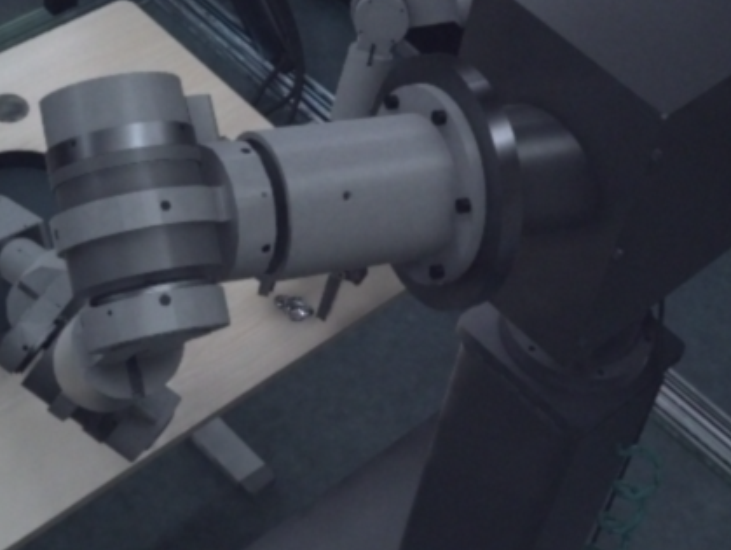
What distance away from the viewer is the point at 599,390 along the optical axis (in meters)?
1.381

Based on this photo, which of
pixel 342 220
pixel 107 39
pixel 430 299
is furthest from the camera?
pixel 107 39

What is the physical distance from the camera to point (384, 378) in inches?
104.83

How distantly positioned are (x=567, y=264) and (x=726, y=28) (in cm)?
19.4

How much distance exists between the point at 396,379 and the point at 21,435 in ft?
3.305

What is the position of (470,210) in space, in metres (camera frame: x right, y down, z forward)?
(0.064, -0.040, 1.006)

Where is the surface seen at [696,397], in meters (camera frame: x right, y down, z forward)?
(0.537, 0.198, 2.652)

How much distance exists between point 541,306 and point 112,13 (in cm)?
117.9

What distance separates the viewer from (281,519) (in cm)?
246.3

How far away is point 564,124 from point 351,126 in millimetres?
150

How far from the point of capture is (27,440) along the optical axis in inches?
68.56

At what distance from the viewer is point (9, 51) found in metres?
2.118

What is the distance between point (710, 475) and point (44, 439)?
1.264m

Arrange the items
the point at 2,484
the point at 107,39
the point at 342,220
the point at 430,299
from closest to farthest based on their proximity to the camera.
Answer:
the point at 342,220
the point at 430,299
the point at 2,484
the point at 107,39

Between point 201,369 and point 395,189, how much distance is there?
0.876 metres

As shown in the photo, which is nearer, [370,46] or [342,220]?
[342,220]

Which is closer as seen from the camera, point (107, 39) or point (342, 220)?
point (342, 220)

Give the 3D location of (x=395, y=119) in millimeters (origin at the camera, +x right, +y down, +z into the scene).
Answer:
(19, -97, 1029)

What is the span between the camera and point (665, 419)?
265.4 cm

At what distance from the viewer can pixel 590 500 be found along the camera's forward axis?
5.120 feet

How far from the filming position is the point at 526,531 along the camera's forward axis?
150.2cm

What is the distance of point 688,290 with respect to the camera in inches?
113.59
